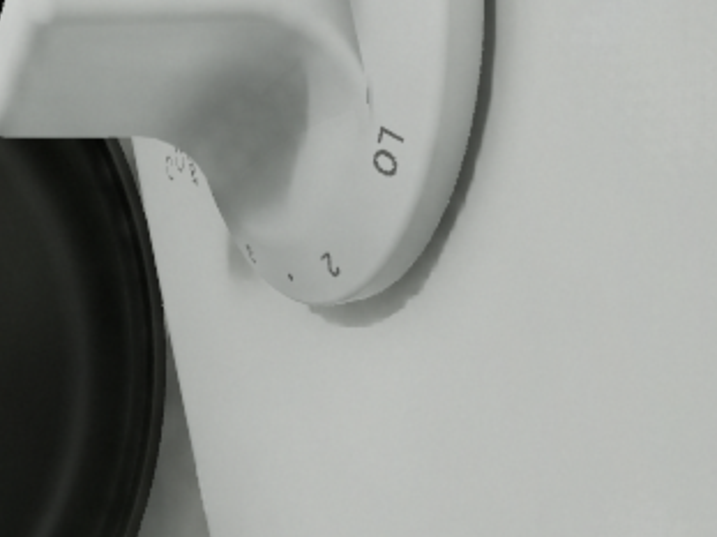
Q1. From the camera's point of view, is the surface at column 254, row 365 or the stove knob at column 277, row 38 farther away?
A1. surface at column 254, row 365

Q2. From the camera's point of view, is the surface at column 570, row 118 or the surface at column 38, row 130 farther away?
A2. surface at column 38, row 130

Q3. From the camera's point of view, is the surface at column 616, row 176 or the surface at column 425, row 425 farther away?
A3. surface at column 425, row 425

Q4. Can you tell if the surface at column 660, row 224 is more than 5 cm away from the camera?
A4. Yes.

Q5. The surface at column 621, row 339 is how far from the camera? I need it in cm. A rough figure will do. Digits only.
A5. 7

